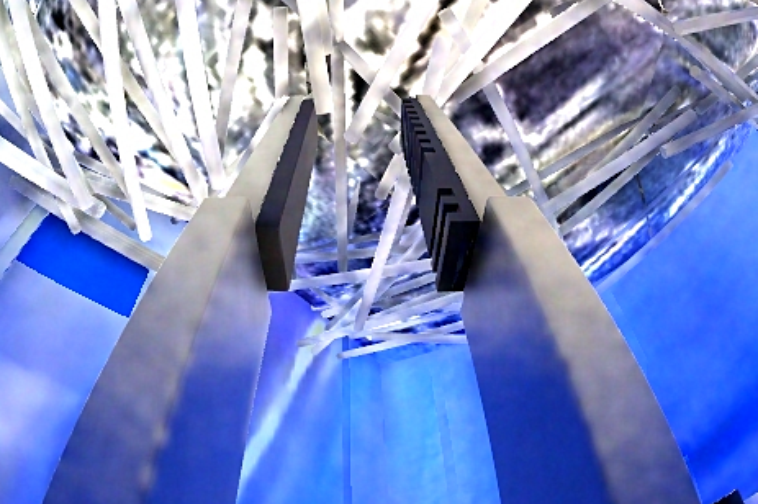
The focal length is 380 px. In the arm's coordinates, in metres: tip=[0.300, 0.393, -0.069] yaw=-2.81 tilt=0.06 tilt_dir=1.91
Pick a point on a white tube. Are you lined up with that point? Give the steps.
White tube: pixel (339, 92)
Spot straight below the gripper: (360, 113)
Error right in the picture ≈ -0.005 m
Error up in the picture ≈ 0.001 m
Picture right, in the arm's axes = (cos(yaw), sin(yaw)) = (cos(-2.81), sin(-2.81)) = (-0.946, -0.326)
Picture up, in the arm's axes = (-sin(yaw), cos(yaw)) = (0.326, -0.946)
Move = error right × picture right + error up × picture up = -0.005 × (-0.946, -0.326) + 0.001 × (0.326, -0.946) = (0.005, 0.001) m
Target = tip + move = (0.300, 0.393) + (0.005, 0.001) = (0.305, 0.394) m
Distance to move = √(0.005² + 0.001²) = 0.005 m
Lined up (within 0.02 m)? 0.005 < 0.02, so yes
